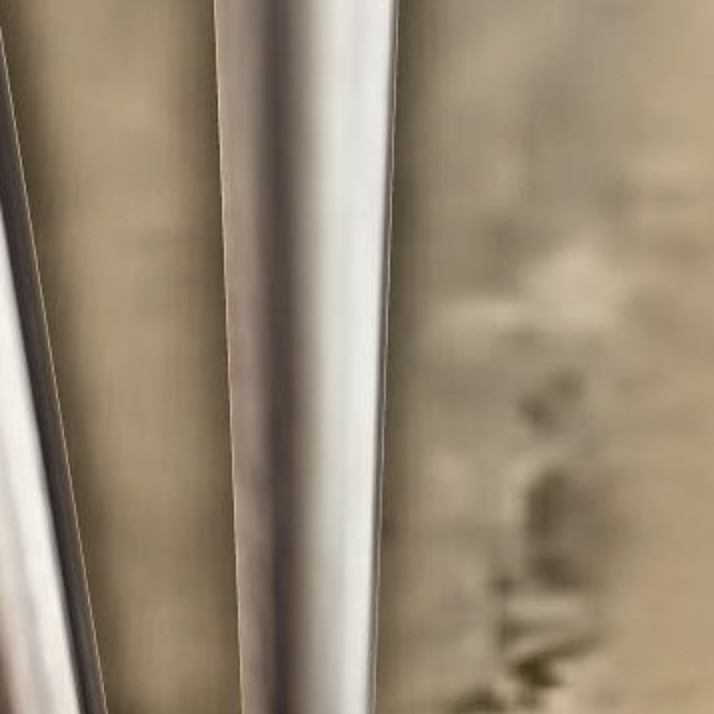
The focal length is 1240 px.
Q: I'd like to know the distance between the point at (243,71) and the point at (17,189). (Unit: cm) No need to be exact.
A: 2 cm or so.
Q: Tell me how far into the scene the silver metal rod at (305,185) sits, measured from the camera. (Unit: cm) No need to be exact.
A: I'd estimate 8 cm.
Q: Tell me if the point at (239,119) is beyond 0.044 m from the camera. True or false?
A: True
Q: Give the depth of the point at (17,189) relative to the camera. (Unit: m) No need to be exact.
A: 0.09 m from the camera.
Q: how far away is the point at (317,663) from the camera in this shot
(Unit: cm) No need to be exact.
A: It's 10 cm away.
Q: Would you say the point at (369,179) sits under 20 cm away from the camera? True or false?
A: True
